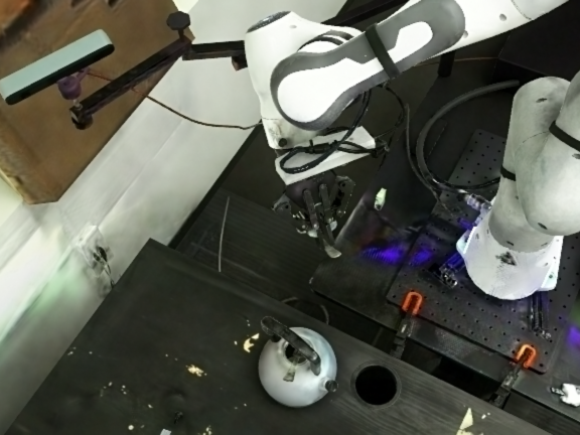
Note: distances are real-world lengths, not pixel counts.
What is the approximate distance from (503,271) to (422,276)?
16.6 centimetres

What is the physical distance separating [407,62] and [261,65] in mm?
234

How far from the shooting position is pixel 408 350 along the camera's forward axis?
214.3 centimetres

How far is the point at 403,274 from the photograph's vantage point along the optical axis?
1.405m

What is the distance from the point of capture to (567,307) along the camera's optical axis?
1.360 m

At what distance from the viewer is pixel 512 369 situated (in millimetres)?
1313

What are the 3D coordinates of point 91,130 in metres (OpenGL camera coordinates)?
(-0.414, 0.181, -1.557)

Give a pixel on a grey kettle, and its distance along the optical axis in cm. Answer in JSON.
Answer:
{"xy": [284, 338], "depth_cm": 122.0}

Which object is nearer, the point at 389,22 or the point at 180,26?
the point at 389,22

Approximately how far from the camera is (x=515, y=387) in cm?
129.5

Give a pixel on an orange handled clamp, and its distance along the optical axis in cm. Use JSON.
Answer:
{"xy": [413, 297], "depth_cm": 136.2}

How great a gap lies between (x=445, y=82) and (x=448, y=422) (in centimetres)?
76.8

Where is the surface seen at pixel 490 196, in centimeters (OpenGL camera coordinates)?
(39.9, 4.1, -149.3)

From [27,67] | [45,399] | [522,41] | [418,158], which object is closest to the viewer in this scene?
[27,67]

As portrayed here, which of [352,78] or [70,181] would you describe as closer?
[352,78]

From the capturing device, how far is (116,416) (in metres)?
1.293

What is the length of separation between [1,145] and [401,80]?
1.648 m

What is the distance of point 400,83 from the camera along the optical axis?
269.0 centimetres

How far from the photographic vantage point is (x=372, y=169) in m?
2.487
